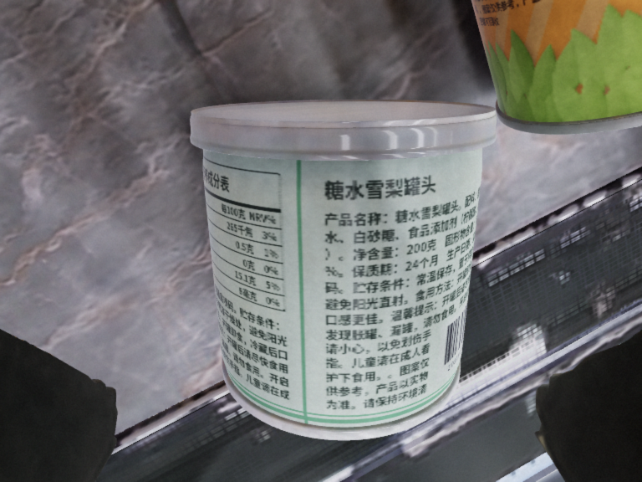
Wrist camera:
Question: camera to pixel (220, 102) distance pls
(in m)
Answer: The camera is 0.132 m from pixel (220, 102).

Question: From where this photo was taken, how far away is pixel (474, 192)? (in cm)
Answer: Depth: 9.5 cm.

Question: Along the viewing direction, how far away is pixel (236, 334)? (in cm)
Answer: Roughly 10.3 cm.

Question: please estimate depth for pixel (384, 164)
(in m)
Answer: Maybe 0.080 m.

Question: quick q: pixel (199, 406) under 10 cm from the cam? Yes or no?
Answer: no

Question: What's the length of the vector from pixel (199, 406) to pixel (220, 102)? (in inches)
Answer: That's roughly 4.0 in.

